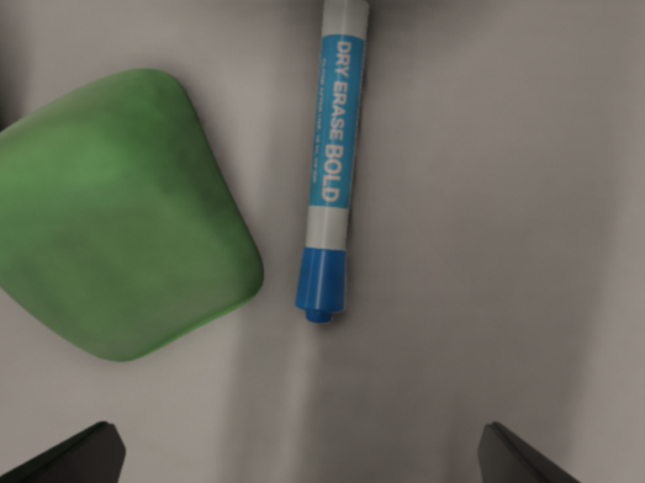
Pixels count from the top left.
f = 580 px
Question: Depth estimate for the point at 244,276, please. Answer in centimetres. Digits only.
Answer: 22.9

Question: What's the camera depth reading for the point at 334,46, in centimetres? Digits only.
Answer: 21.4

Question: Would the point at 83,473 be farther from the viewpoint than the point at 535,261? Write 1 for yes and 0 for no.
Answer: 0

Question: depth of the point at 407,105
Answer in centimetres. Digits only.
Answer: 22.8

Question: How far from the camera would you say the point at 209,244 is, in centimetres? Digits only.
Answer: 21.1

